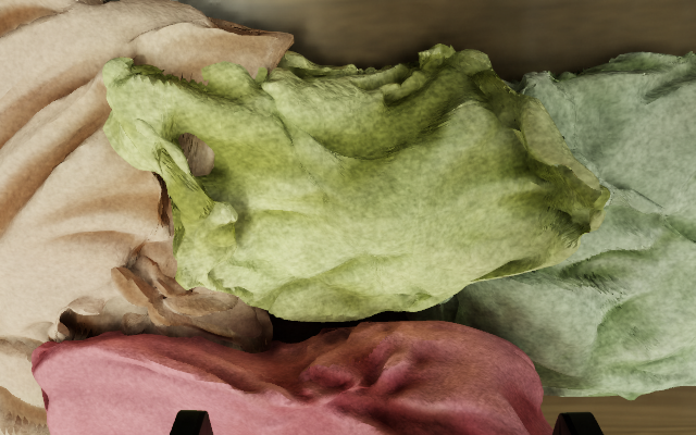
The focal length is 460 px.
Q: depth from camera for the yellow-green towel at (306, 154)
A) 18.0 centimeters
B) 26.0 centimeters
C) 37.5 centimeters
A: A
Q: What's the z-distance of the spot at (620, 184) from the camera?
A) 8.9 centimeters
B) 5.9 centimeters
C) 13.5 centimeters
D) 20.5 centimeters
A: D
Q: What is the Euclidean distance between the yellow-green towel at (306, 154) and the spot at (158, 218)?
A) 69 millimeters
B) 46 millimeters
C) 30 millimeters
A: A
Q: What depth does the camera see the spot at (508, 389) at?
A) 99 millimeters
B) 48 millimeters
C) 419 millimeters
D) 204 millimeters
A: D
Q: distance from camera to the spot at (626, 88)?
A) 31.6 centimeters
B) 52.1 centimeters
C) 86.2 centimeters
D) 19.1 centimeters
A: D
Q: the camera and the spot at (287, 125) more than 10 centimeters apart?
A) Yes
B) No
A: A
